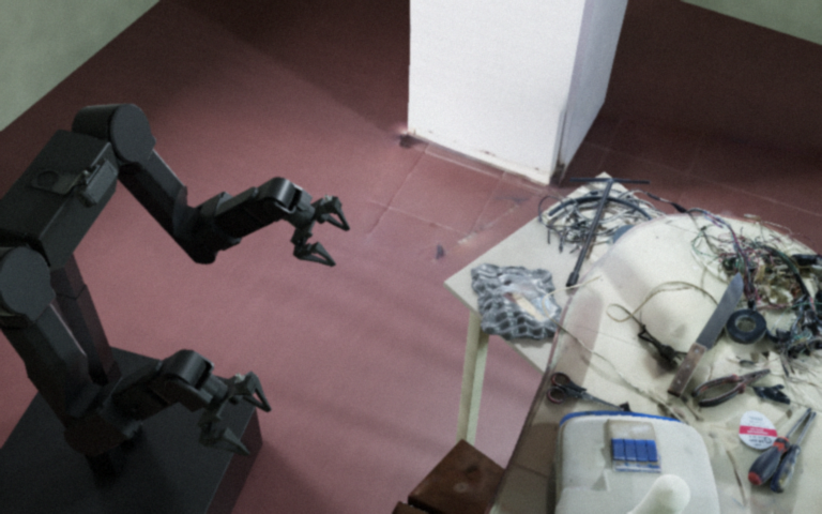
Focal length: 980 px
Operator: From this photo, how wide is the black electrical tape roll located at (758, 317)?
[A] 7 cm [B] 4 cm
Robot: [A] 7 cm
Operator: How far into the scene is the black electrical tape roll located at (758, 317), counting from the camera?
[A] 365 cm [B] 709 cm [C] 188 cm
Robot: [C] 188 cm
